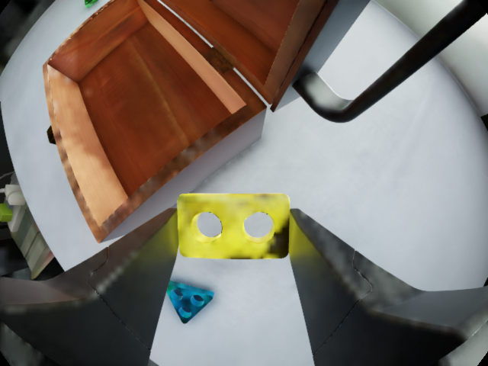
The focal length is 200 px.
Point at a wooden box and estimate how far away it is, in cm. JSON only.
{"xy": [117, 114], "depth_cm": 17.3}
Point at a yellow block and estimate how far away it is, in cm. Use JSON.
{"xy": [279, 211], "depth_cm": 7.7}
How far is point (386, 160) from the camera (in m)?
0.170
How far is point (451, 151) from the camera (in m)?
0.167
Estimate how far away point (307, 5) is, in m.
0.047
